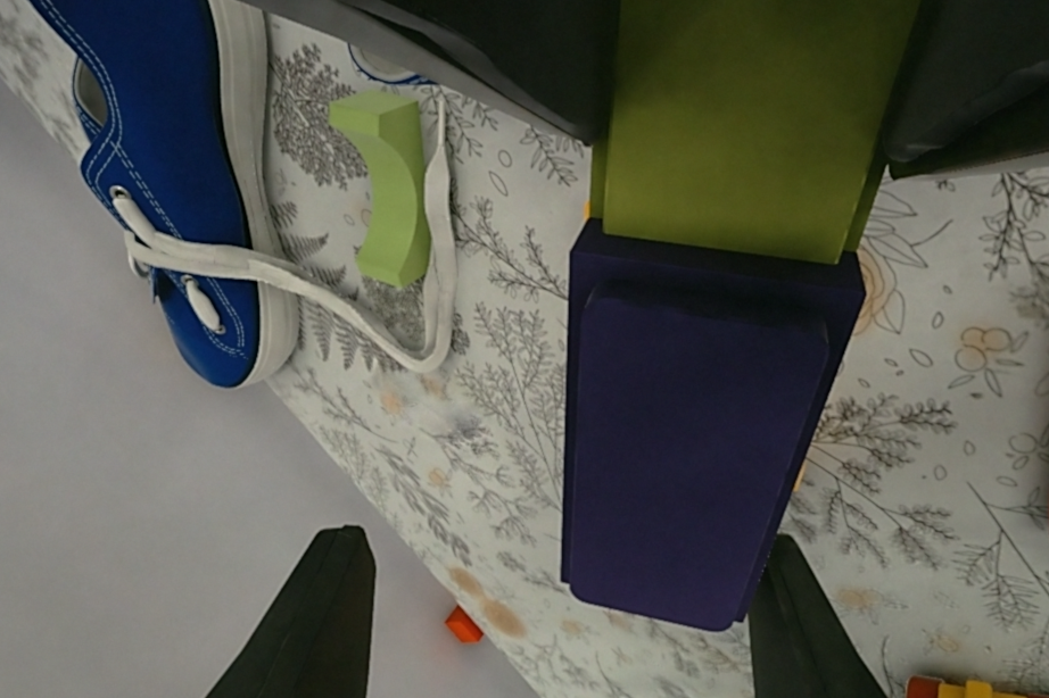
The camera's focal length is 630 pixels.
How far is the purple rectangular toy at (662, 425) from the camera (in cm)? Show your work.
Actual span ~ 3.2 cm
Edge pixels: (564, 413), (809, 445)
Span in the image = sqrt((809 - 564)**2 + (445 - 413)**2) = 247 px
Depth = focal length * actual span / span in the image = 630 * 3.2 / 247 = 8.2 cm
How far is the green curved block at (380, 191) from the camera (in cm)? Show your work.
Actual span ~ 7.9 cm
Edge pixels: (371, 90), (390, 284)
Span in the image = sqrt((390 - 371)**2 + (284 - 90)**2) = 195 px
Depth = focal length * actual span / span in the image = 630 * 7.9 / 195 = 25.5 cm
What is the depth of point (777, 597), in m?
0.101
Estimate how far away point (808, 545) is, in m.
0.288
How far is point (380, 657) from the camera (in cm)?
46.9
